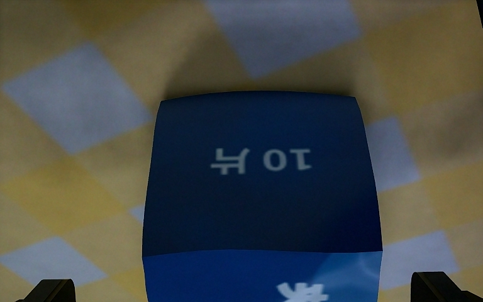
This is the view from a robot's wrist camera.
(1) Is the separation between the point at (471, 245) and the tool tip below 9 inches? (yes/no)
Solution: yes
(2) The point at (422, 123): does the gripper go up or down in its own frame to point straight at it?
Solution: up
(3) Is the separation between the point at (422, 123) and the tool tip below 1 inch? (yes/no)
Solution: no
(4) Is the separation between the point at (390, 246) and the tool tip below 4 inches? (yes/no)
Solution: yes
